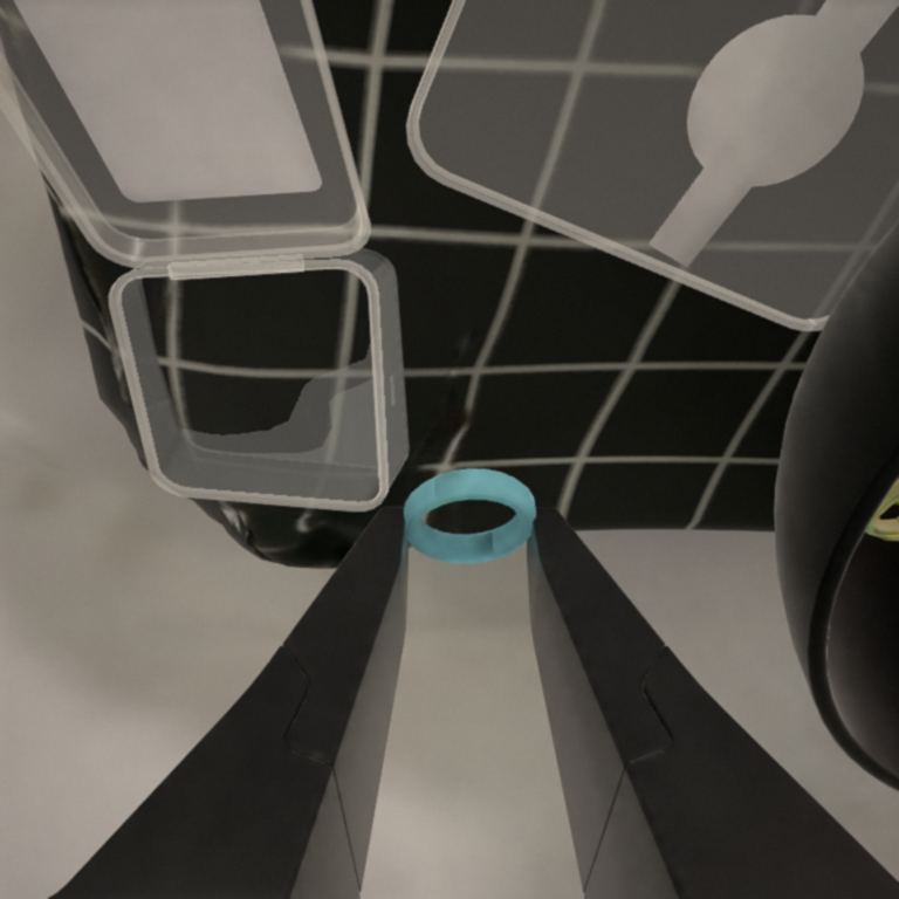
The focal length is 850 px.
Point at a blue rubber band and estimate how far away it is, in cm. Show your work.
Position in the image: (506, 487)
Edges: (406, 522), (536, 509)
Size in the image = √((536 − 406)² + (522 − 509)²) = 131 px
Actual size ≈ 1.9 cm
Distance = focal length × actual size / size in the image = 850 × 1.9 / 131 = 12.3 cm
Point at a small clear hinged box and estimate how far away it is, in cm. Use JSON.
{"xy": [138, 110], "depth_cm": 13.9}
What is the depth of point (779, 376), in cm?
20.4
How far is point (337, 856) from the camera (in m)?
0.091
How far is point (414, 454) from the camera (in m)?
0.210
